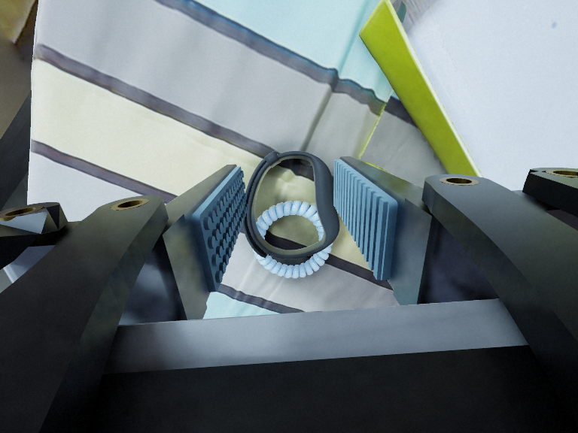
How far from the black fitness band @ (330,231) is the point at (217,244)? (in centimeters) Use a full sentence.
Between the point at (217,244) and the black fitness band @ (330,231), the distance is 8.3 cm.

distance from the point at (173,210) to the point at (335,306)? (in centimeters) Use a full sentence.
The distance of the point at (173,210) from the point at (335,306) is about 16.7 cm.

What distance separates the point at (335,306) from the camera? (in centimeters) Use a full sentence.
Judging by eye, the point at (335,306) is 19.3 cm from the camera.

How far away does the black fitness band @ (330,231) sit from the point where this was shot? (in centimeters) Use a full sentence.
The depth of the black fitness band @ (330,231) is 13.8 cm.

How far is the point at (101,28) located from the point at (127,148)? (in centimeters) Use a full sentence.
The 3D distance between the point at (101,28) and the point at (127,148) comes to 6.1 cm.

